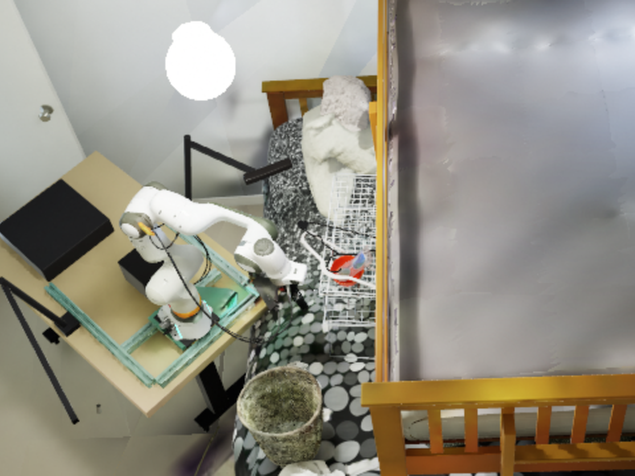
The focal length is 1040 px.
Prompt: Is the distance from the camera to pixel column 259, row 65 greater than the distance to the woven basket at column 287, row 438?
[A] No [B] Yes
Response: B

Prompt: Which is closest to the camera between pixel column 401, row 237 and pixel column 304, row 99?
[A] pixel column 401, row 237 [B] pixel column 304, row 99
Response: A

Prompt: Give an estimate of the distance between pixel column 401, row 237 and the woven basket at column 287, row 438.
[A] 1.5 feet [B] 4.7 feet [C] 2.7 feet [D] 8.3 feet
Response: C

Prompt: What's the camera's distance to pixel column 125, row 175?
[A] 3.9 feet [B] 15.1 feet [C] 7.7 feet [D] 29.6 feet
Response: B

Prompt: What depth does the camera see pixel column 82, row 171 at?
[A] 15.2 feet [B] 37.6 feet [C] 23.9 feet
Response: A

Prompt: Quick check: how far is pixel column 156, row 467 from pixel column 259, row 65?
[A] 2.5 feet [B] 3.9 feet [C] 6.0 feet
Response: C

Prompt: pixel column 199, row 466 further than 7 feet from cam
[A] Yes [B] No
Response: A

